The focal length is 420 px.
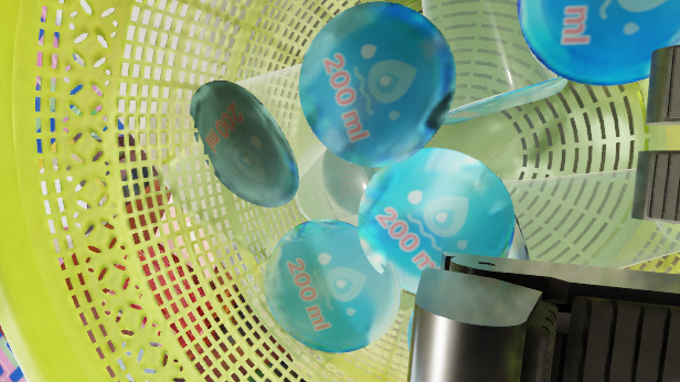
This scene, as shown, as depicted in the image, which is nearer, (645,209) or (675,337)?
(675,337)

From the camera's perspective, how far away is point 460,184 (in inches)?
7.30

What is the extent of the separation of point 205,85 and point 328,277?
0.111 m

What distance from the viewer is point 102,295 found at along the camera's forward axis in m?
0.187

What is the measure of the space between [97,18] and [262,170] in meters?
0.091

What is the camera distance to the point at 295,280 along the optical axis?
8.61 inches

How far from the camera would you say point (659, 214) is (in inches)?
5.11

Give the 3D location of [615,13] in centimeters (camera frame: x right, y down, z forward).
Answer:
(10.3, -6.6, 15.8)

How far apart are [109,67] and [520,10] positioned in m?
0.172

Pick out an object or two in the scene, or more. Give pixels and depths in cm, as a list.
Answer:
- water cup (427,218): 19.2 cm

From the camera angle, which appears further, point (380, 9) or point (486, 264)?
point (380, 9)

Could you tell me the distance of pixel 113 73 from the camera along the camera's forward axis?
0.611 ft

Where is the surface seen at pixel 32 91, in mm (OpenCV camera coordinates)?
(-117, -38, 163)

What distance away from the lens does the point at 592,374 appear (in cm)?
6.1

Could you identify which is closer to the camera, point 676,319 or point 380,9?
point 676,319

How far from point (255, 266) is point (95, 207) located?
0.302ft

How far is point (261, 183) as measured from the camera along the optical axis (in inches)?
8.58

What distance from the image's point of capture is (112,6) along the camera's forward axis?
17.4cm
